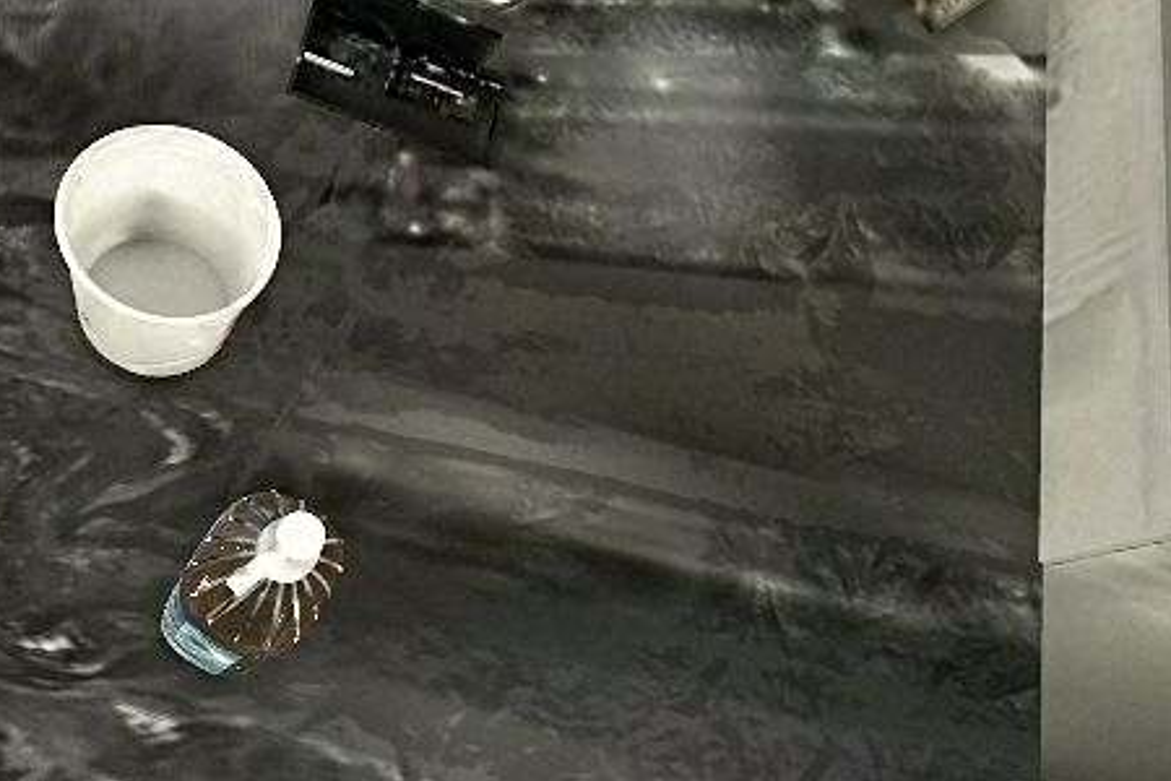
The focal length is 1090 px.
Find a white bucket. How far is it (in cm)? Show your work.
Location: (212, 240)
Endpoints: (139, 125), (205, 361)
Apparent size = sqrt((205 - 139)**2 + (361 - 125)**2) = 245 px
True size ~ 19.4 cm
Depth = focal length * true size / apparent size = 1090 * 19.4 / 245 = 86.3 cm
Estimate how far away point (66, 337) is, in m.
0.90
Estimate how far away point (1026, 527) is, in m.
1.20
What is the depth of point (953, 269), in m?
1.26
